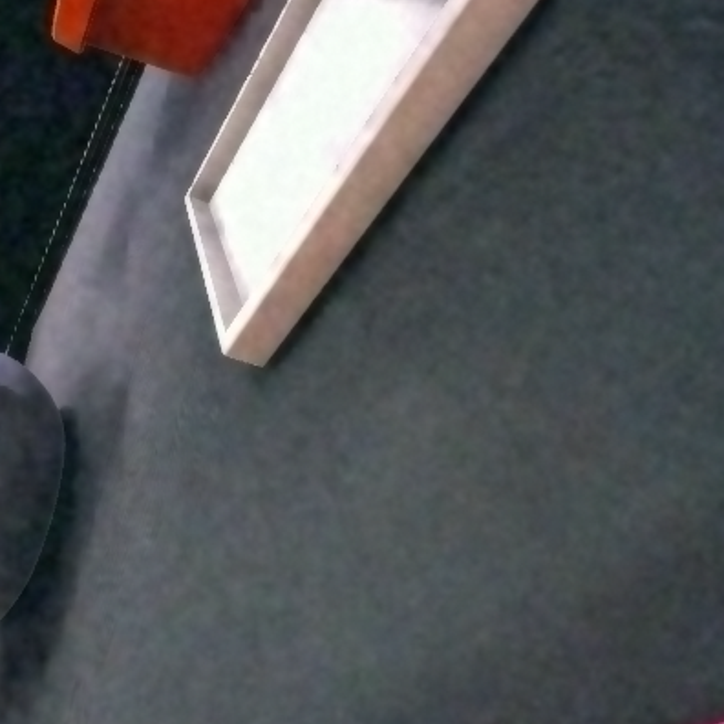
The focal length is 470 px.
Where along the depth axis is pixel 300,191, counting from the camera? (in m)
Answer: 0.081m
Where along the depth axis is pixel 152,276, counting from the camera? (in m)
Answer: 0.150m
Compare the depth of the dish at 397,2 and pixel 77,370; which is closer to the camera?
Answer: The dish at 397,2
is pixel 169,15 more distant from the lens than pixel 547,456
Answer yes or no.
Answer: Yes
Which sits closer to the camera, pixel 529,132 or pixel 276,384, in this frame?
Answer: Pixel 529,132
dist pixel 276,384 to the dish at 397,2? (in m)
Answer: 0.064m
